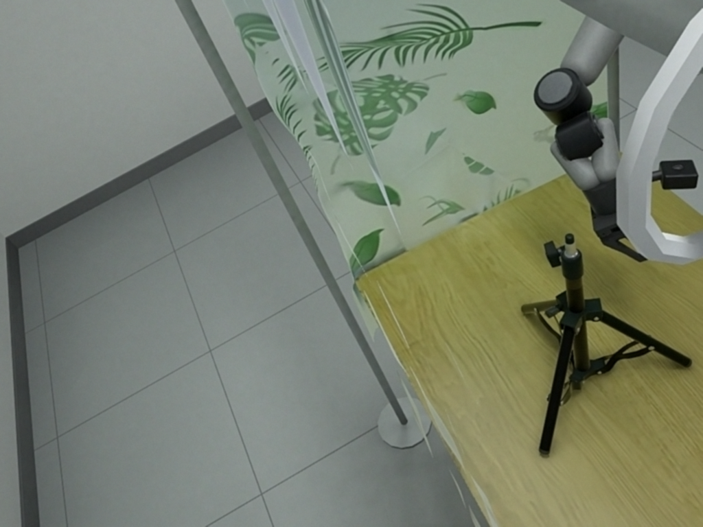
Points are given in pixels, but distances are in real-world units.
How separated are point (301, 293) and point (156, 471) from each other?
0.760 m

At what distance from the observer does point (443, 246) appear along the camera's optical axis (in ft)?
4.316

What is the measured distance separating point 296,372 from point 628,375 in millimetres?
1296

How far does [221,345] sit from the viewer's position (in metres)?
2.332

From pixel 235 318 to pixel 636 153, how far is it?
237.7 cm

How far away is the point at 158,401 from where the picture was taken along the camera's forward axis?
225.5 cm

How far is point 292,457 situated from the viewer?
1.960m

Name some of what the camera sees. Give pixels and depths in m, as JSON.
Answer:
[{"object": "black tripod stand", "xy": [571, 268], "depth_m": 0.848}]

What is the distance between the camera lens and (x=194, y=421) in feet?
7.066

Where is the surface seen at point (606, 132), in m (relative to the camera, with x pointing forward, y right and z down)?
(0.873, 0.337, -0.173)

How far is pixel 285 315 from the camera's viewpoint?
7.641 ft

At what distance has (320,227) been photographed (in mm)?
2570

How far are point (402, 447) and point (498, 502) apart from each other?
0.916 metres

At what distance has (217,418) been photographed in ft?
6.997

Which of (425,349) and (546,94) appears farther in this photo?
(425,349)

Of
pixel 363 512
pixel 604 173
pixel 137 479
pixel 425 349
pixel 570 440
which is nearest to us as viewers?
pixel 604 173

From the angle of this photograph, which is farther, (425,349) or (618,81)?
(618,81)

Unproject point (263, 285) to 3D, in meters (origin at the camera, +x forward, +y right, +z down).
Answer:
(2.462, -0.329, 0.081)
